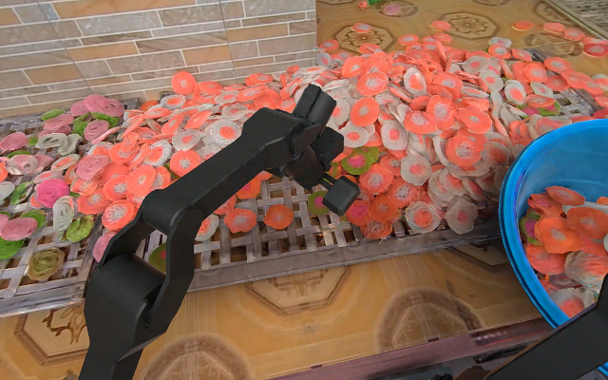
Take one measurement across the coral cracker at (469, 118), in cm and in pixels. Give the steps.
Real size ≈ 7.4 cm
Endpoints: (457, 112), (490, 128)
Size in the image = √((490 - 457)² + (128 - 112)²) = 37 px
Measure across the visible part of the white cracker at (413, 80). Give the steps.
Real size ≈ 6.9 cm
Endpoints: (409, 68), (419, 95)
Size in the image = √((419 - 409)² + (95 - 68)²) = 29 px
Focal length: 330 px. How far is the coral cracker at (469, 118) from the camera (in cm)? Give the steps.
Depth = focal length × real size / size in the image = 330 × 7.4 / 37 = 66.0 cm
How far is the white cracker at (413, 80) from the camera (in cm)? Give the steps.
Depth = focal length × real size / size in the image = 330 × 6.9 / 29 = 78.5 cm
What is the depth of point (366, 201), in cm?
70.1
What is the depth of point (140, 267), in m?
0.32
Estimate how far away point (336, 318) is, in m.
0.58
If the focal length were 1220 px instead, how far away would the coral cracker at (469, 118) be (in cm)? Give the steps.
Depth = focal length × real size / size in the image = 1220 × 7.4 / 37 = 244.0 cm
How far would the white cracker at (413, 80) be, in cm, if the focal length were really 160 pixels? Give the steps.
Depth = focal length × real size / size in the image = 160 × 6.9 / 29 = 38.1 cm
